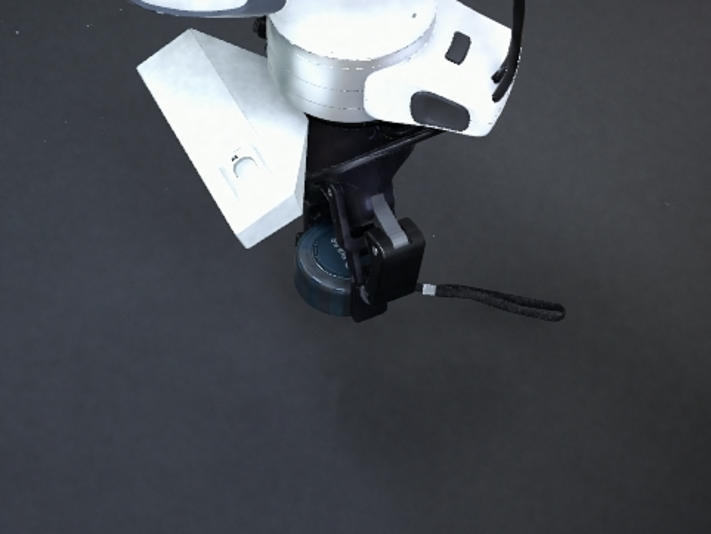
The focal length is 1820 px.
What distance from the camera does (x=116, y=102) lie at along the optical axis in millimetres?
1291

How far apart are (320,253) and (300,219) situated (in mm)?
140

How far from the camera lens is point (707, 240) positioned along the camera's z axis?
123.2 cm

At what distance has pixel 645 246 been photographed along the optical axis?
1.227 m

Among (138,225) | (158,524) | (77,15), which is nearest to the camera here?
(158,524)

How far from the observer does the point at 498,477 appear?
43.49 inches

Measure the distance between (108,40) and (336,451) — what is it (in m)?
0.392

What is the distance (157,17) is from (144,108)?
9.5 centimetres

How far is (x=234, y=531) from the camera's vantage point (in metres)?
1.073

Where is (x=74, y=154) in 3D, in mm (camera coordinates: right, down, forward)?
(-194, -77, 1258)

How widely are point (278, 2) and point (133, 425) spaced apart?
1.110 feet

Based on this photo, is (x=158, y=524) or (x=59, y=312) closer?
(x=158, y=524)

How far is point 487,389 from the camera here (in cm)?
114.6

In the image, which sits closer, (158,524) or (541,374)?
(158,524)

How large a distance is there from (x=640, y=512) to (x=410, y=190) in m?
0.287

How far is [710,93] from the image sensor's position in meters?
1.322

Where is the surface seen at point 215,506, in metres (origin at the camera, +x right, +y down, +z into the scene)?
(-0.083, 0.142, 1.083)

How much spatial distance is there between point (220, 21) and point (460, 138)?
0.677ft

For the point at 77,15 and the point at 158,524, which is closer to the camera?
the point at 158,524

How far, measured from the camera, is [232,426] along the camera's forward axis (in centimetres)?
112.0

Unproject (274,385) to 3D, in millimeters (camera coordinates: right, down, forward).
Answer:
(-51, 74, 1141)

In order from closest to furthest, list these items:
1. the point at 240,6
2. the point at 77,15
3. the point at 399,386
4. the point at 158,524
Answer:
1. the point at 240,6
2. the point at 158,524
3. the point at 399,386
4. the point at 77,15

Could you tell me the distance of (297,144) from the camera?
93.4 cm
